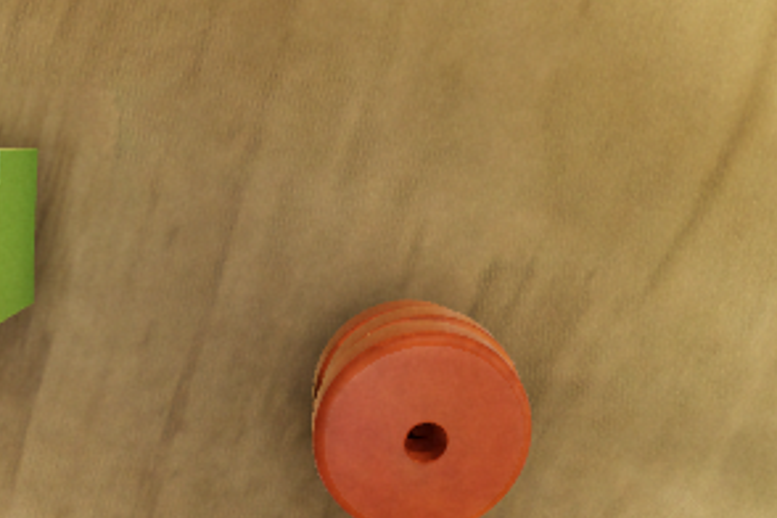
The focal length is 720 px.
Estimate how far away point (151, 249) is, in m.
0.14
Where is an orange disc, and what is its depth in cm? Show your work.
Position in the image: (429, 376)
Edge pixels: (312, 428), (530, 428)
Size in pixels = 530 − 312 = 218 px
Physical size ≈ 3.6 cm
Distance from the camera = focal length × physical size / size in pixels = 720 × 3.6 / 218 = 11.9 cm
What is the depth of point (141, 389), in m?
0.15
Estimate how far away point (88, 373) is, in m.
0.14
